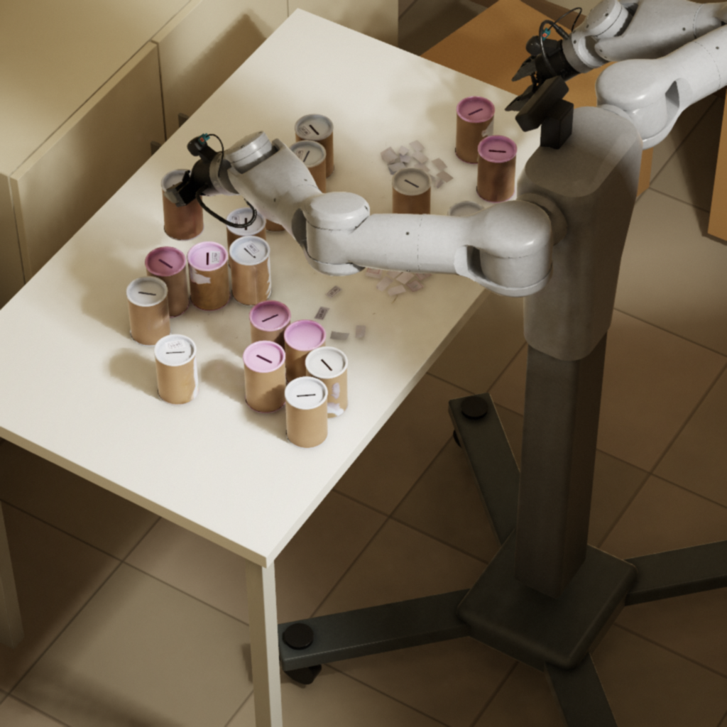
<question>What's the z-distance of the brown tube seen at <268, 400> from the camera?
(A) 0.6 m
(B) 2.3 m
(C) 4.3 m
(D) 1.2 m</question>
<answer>C</answer>
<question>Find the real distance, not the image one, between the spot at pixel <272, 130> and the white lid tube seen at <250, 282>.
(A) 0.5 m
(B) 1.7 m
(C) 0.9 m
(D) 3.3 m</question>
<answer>A</answer>
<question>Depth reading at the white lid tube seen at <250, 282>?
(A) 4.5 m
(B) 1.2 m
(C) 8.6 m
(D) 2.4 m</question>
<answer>A</answer>
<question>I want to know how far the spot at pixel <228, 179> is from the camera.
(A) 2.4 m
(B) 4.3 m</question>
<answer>B</answer>
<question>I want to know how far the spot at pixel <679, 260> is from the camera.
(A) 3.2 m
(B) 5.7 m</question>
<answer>B</answer>
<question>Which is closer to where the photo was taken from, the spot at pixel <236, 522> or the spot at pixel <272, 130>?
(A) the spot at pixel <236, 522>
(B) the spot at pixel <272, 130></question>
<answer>A</answer>
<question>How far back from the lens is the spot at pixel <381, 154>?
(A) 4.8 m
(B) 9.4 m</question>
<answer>A</answer>
